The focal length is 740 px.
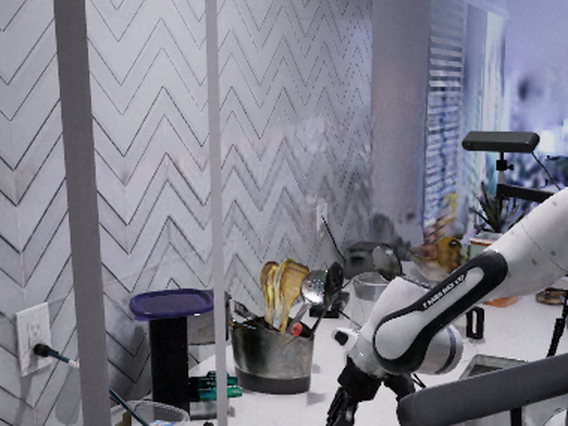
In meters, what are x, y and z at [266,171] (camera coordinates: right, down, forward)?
(-0.049, -0.121, 2.178)

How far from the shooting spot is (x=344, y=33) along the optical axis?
2620mm

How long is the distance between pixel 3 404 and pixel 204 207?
0.714 meters

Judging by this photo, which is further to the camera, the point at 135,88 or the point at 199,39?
the point at 199,39

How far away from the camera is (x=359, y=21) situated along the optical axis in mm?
2737

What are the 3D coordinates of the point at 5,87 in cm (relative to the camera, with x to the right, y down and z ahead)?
(-47.2, -21.2, 131.4)

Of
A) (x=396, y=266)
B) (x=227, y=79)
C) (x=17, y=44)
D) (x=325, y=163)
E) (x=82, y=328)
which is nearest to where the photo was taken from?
(x=82, y=328)

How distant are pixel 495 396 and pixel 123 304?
121.1 cm

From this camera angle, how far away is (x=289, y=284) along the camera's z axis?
1.798 m

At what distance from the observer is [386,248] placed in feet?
6.017

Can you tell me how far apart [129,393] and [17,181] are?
22.53 inches

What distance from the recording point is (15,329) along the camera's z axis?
1.366 m

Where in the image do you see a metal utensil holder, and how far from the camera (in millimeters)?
[287,365], 1693 millimeters

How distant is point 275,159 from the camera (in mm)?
2223

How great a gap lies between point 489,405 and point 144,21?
1314 mm

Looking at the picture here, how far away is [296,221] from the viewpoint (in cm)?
238.2

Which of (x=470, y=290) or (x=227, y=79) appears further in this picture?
(x=227, y=79)

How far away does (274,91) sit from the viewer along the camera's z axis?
218.5cm
